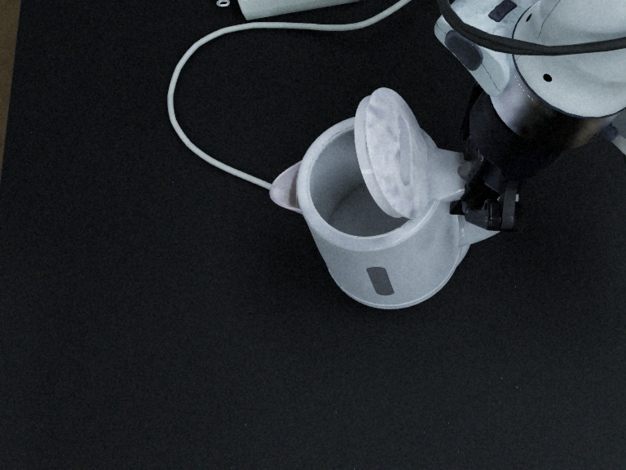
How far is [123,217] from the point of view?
3.485 ft

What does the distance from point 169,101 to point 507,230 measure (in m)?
0.502

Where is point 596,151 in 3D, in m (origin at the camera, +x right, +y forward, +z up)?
(0.285, 0.988, 0.084)

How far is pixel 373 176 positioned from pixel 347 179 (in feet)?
0.689

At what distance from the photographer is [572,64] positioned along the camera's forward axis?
57.2 centimetres

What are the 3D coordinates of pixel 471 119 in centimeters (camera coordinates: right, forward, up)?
(11.5, 70.7, 8.3)

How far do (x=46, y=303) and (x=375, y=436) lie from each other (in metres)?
0.384

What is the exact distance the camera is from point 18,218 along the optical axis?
42.81 inches

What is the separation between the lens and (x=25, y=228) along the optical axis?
1.081 meters

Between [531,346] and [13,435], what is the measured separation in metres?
0.530

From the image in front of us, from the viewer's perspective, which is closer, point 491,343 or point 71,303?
point 491,343

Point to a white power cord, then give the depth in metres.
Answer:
(170, 95), 1.100 metres

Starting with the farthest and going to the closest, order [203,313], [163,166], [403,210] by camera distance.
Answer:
[163,166]
[203,313]
[403,210]

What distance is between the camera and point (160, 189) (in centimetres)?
106.6

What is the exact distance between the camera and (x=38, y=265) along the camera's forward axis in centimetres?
106.0

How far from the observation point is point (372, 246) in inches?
30.63

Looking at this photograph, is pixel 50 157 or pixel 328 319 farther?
pixel 50 157

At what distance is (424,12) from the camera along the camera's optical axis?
1.084 metres

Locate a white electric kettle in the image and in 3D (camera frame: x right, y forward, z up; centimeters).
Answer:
(381, 192), at (5.0, 72.0, 3.2)
